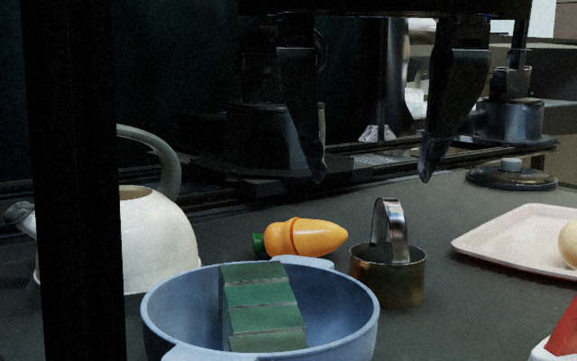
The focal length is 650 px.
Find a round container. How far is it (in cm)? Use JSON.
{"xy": [376, 264], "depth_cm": 45.1}
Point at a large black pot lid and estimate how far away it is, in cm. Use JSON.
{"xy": [539, 179], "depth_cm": 84.3}
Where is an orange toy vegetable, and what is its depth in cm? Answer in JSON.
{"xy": [282, 234], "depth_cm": 54.5}
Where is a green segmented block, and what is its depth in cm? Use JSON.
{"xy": [261, 293], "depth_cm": 34.0}
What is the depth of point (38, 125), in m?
0.19
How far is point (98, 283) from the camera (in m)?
0.20
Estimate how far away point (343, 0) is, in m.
0.33
